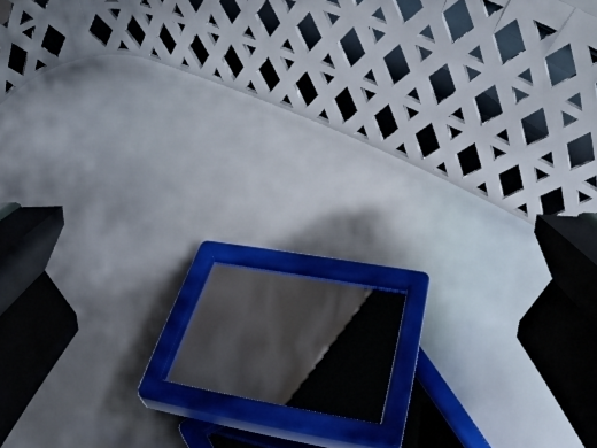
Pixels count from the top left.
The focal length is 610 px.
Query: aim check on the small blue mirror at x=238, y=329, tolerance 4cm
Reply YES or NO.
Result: YES
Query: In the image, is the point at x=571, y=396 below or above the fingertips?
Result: below
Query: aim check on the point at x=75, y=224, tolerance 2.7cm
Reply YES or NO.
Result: NO
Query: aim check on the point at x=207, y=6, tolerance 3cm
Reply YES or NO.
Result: NO
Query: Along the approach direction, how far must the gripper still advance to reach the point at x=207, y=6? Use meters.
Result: ~0.071m
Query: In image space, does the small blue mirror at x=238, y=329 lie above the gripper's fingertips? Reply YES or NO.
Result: NO
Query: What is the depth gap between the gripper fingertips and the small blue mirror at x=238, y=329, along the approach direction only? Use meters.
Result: ~0.015m
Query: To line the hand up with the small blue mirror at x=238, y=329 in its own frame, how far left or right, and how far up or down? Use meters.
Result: left by 0.013m; down by 0.023m
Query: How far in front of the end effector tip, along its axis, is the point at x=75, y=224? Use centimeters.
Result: ~4.6cm
